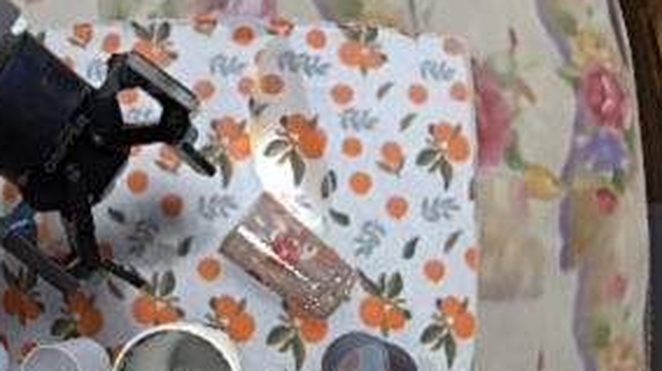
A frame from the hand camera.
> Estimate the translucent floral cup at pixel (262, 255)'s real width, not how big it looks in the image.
5.7 cm
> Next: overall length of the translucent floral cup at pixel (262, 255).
10.5 cm
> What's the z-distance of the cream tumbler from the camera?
44.7 cm
